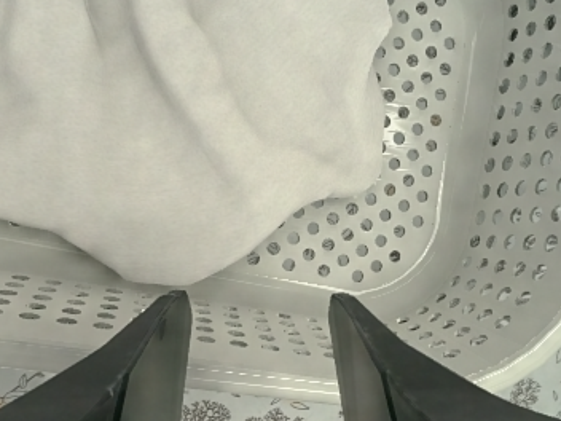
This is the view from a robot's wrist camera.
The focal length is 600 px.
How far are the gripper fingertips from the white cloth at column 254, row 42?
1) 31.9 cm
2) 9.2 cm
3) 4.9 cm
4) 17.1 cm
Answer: 4)
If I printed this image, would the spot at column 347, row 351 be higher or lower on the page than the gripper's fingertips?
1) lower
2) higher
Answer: 1)
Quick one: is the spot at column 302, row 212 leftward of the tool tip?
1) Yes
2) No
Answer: 2)
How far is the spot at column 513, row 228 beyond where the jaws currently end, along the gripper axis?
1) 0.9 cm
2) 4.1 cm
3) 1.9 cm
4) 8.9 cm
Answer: 4)
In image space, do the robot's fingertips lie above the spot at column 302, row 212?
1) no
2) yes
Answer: 1)
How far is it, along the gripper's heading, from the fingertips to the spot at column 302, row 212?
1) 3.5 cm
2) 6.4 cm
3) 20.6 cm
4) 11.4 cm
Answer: 4)
